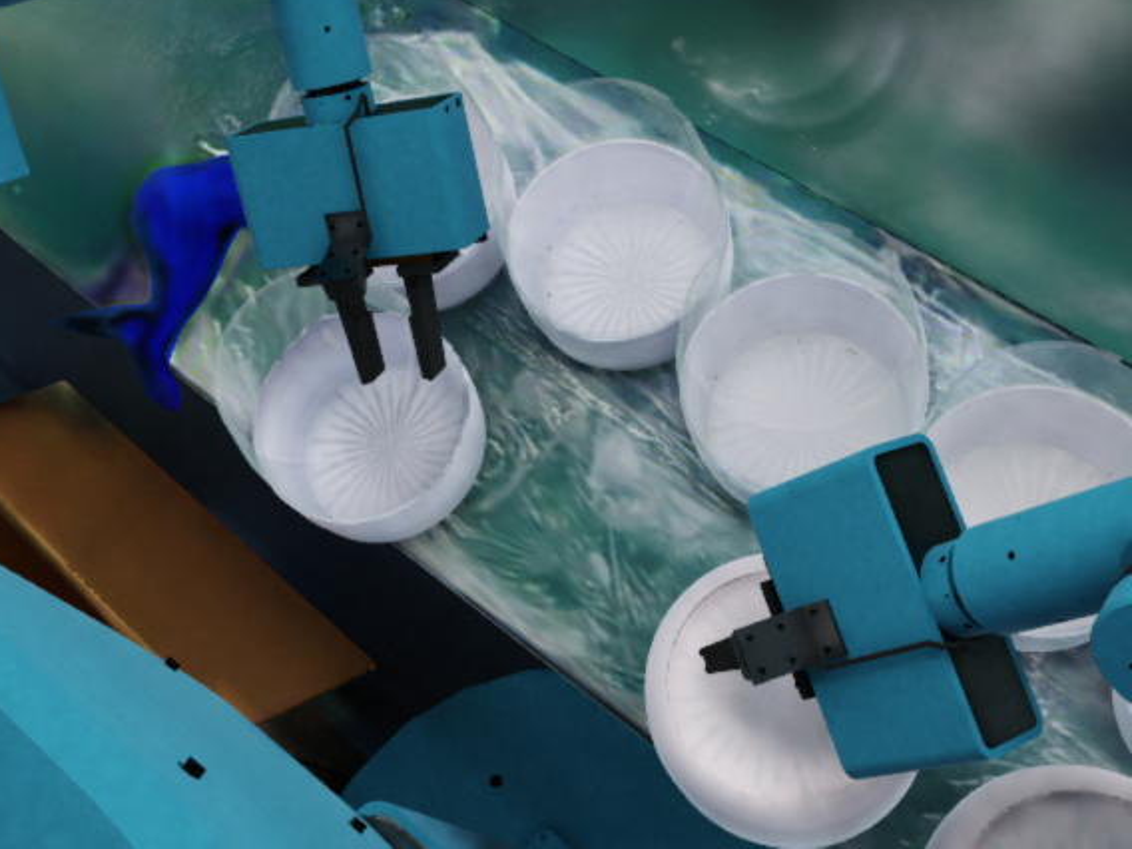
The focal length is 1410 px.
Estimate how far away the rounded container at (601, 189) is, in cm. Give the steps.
Real size ≈ 21.0 cm
Edges: (566, 83), (659, 364)
Apparent size = √((659 - 566)² + (364 - 83)²) = 296 px
Distance = focal length · real size / apparent size = 1410 · 21.0 / 296 = 100.0 cm
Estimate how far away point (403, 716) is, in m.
1.754
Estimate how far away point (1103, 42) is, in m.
1.076
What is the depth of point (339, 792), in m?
1.492
